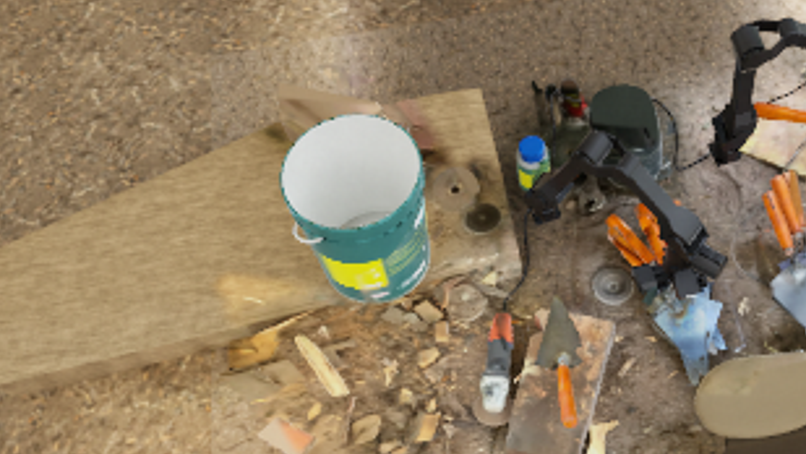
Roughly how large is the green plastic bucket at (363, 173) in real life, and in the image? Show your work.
True size ≈ 42.5 cm
Edge pixels: (346, 114), (361, 302)
Apparent size = √((361 - 346)² + (302 - 114)²) = 189 px
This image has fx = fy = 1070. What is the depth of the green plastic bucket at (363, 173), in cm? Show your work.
Distance = focal length × true size / apparent size = 1070 × 42.5 / 189 = 240.6 cm
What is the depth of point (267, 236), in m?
2.618
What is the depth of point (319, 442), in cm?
247.1
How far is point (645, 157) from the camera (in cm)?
255.5
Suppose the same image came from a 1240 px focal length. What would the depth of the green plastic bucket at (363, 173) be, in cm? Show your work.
Distance = focal length × true size / apparent size = 1240 × 42.5 / 189 = 278.8 cm
